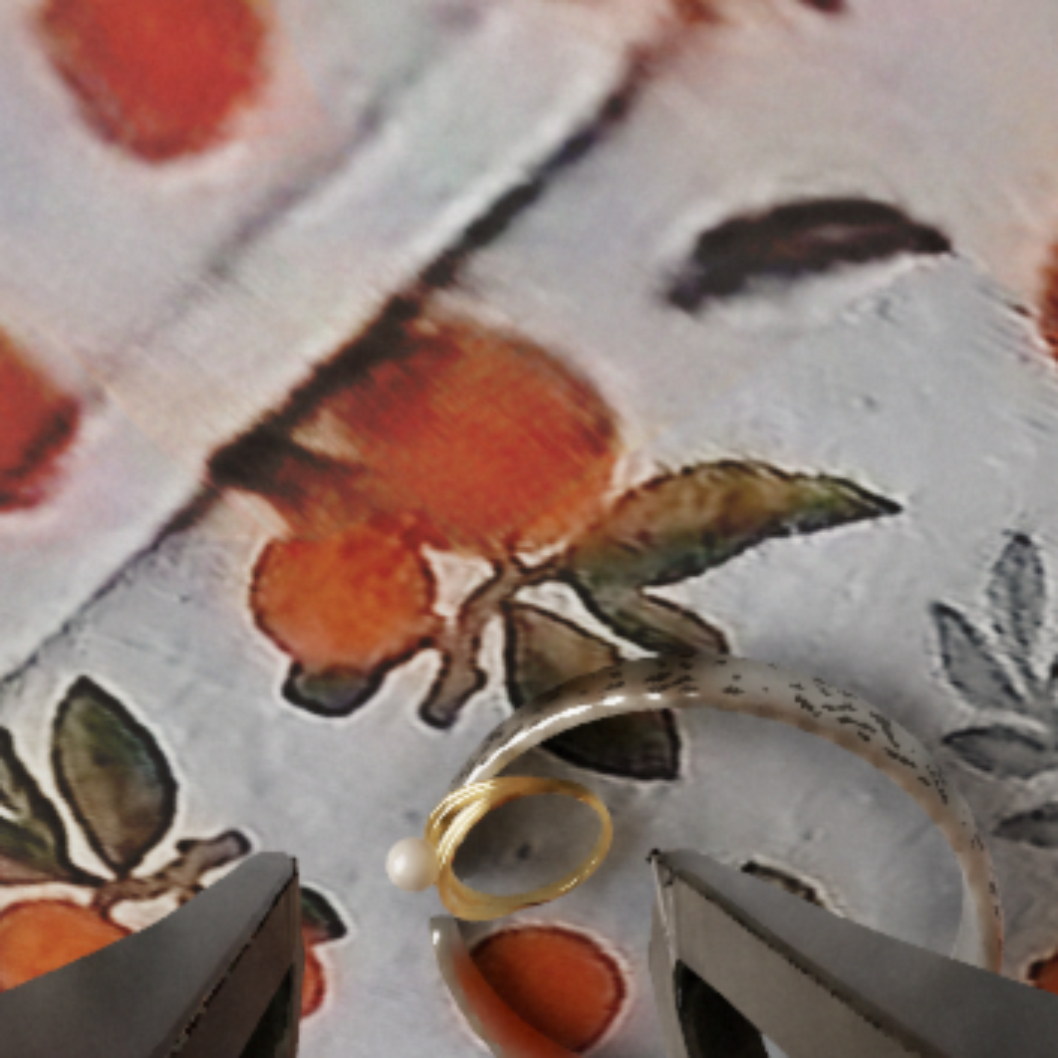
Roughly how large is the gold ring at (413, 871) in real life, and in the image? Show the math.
True size ≈ 2.6 cm
Edge pixels: (392, 881), (606, 810)
Size in pixels = √((606 − 392)² + (881 − 810)²) = 225 px
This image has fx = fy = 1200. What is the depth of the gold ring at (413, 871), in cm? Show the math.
Depth = focal length × true size ÷ size in pixels = 1200 × 2.6 ÷ 225 = 13.9 cm
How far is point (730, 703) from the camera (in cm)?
12.4
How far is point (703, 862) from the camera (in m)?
0.119
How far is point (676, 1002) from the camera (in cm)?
11.8
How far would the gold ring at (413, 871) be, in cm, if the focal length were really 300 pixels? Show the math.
Depth = focal length × true size ÷ size in pixels = 300 × 2.6 ÷ 225 = 3.5 cm
